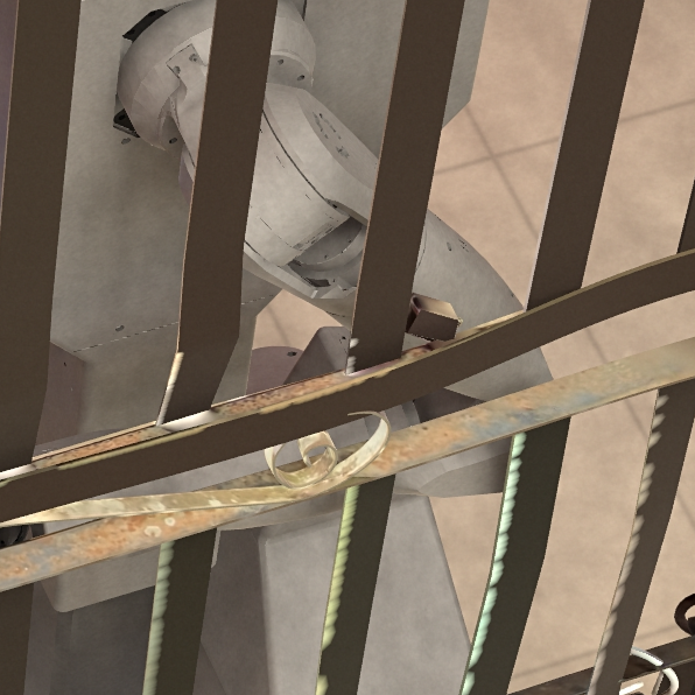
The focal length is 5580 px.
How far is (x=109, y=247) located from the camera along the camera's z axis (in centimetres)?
448.4

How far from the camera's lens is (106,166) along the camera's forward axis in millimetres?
4392

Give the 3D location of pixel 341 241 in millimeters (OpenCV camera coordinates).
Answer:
(-5, -81, 4310)

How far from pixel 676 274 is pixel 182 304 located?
17.90 inches

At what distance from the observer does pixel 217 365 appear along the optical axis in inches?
165.73

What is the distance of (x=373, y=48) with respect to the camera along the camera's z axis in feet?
14.48

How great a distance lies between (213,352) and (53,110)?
37.8cm

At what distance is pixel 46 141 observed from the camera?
389.3 cm

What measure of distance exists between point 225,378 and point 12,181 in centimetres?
82.1

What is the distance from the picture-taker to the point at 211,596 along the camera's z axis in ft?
16.79

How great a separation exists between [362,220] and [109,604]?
0.83 metres

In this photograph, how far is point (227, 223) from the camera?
4.07 metres

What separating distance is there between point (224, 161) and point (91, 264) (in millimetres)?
506

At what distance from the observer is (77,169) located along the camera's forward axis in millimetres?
4380

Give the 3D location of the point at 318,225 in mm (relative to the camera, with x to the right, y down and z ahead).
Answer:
(-22, -93, 4237)

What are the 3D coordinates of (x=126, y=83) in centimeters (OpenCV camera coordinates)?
(-17.0, -20.3, 429.3)

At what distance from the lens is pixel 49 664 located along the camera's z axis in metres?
5.06

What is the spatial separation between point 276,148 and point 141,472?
267mm
